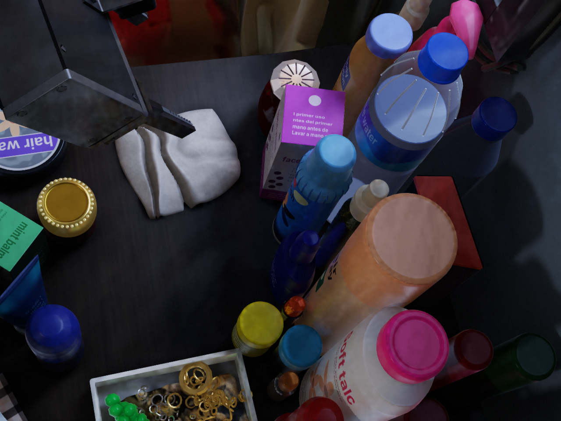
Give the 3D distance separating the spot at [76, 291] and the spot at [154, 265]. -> roughly 2.9in
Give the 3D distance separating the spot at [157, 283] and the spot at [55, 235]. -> roughly 4.1in
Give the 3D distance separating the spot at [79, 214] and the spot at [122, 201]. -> roughly 3.1in
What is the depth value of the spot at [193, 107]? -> roughly 32.0in
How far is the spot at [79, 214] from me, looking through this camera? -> roughly 27.1in
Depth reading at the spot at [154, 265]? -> roughly 29.4in
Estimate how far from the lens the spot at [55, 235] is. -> roughly 27.8in
